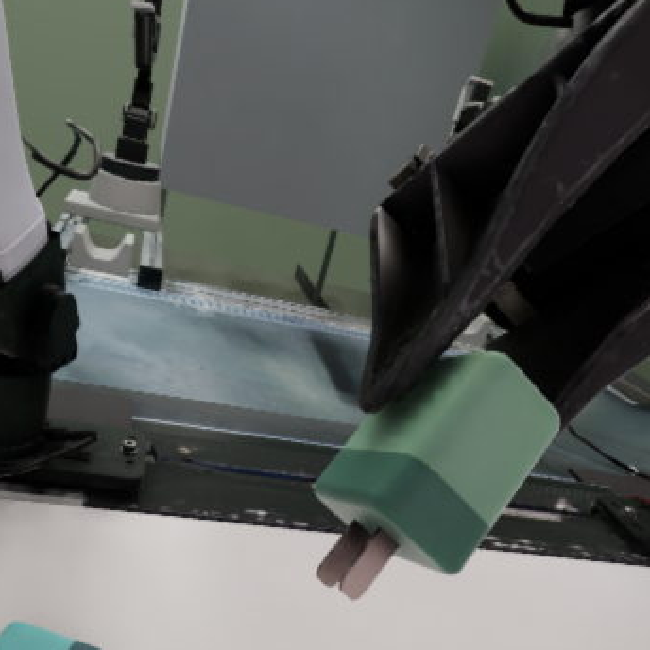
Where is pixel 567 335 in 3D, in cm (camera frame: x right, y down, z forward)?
(6.6, 0.4, 19.0)

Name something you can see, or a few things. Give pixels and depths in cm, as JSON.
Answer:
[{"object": "green plug block", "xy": [427, 471], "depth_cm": 13.7}]

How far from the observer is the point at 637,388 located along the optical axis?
1036mm

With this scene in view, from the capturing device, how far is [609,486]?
684mm

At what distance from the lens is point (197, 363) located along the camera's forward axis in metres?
0.72

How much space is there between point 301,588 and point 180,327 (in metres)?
0.45

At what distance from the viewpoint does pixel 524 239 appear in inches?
6.48

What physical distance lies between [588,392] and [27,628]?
0.871ft

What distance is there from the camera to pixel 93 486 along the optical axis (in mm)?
448

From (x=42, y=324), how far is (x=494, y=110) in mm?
295

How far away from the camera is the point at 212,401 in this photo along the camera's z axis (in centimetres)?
63.7

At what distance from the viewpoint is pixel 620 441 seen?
841 millimetres

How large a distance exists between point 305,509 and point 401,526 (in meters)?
0.38

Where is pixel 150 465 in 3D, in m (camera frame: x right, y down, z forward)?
(-0.130, 0.106, 0.503)

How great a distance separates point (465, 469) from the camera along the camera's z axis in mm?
140

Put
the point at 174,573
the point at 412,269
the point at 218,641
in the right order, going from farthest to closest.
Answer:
the point at 174,573 → the point at 218,641 → the point at 412,269

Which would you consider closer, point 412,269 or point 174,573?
point 412,269
